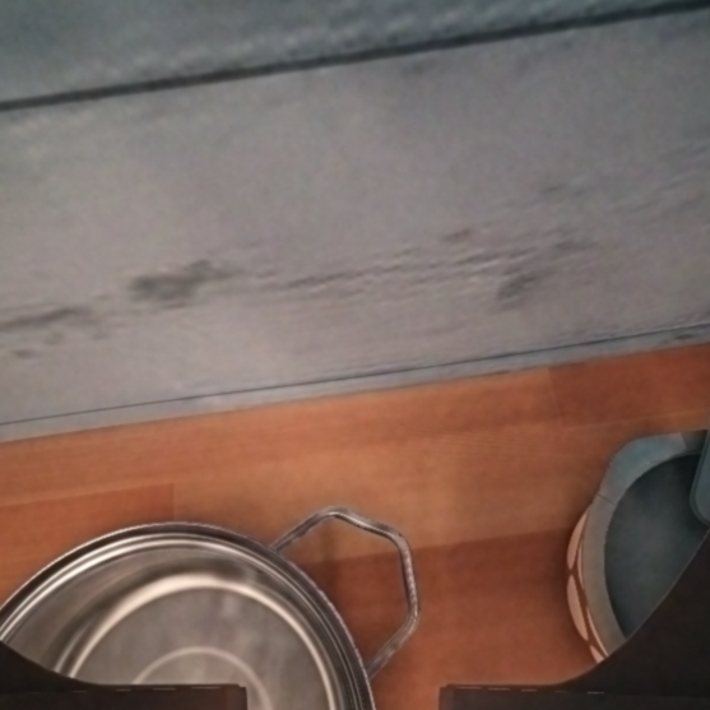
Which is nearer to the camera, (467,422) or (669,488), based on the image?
(669,488)

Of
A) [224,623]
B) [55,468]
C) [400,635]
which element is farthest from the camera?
[55,468]

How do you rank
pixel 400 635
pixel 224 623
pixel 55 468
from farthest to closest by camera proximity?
pixel 55 468 → pixel 224 623 → pixel 400 635

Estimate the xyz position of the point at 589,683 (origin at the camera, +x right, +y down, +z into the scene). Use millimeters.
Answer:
(18, 25, 45)

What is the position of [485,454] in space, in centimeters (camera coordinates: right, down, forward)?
(3.8, 2.9, 17.7)

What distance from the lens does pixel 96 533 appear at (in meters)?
0.18

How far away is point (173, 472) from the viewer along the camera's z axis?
182mm

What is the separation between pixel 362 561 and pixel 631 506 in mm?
71

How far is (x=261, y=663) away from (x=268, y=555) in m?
0.04

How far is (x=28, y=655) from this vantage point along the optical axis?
150 mm

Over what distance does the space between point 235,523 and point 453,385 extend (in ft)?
0.25

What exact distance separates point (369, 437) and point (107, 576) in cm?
7.9

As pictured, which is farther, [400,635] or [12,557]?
[12,557]

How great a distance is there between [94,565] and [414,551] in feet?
0.27

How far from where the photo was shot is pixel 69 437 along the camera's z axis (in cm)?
18.9

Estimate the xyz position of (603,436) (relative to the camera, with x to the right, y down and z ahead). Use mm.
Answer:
(72, 24, 176)

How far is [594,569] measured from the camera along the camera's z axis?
132 mm

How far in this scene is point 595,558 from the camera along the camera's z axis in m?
0.13

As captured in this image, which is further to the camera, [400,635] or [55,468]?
[55,468]

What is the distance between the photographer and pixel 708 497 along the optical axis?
0.431 feet

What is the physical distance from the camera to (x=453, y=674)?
154 mm

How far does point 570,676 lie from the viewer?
152 millimetres

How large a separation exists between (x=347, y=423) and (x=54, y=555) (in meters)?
0.09
